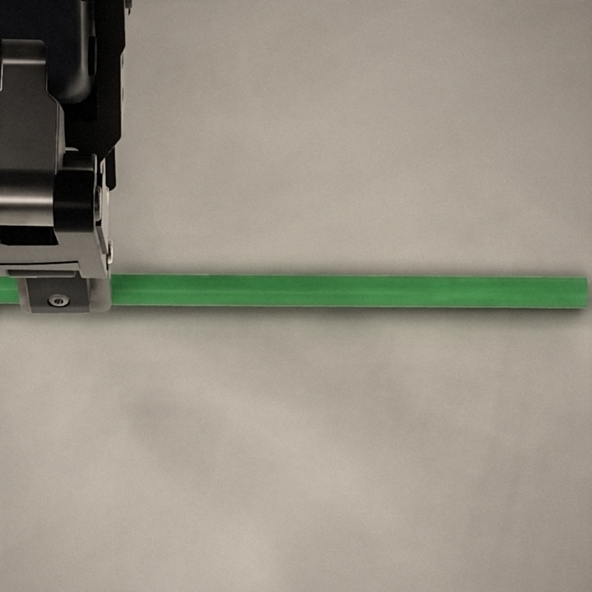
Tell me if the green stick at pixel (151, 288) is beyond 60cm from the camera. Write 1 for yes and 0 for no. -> 0
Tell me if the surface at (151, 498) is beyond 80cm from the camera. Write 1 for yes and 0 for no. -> 0
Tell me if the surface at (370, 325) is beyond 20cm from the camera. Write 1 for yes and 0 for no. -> 1
